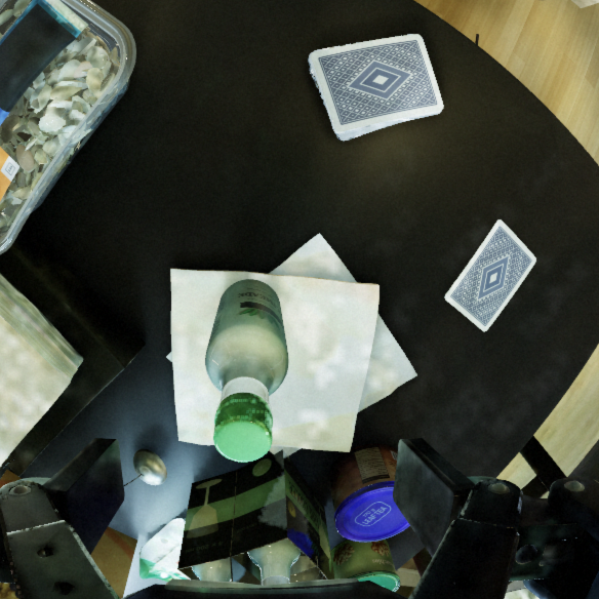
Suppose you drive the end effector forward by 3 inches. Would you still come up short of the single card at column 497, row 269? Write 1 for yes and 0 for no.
1

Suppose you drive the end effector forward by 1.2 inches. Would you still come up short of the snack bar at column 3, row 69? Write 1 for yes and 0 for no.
1

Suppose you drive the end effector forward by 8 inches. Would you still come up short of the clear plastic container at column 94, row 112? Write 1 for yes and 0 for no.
0

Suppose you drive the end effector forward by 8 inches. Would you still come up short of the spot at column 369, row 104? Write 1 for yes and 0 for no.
0

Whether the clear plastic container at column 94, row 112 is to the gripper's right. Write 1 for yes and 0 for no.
0

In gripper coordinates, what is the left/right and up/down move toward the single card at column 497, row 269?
right 8.5 inches / up 3.2 inches

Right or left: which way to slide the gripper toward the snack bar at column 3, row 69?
left

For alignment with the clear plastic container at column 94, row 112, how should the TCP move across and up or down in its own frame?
left 3.8 inches / up 6.5 inches

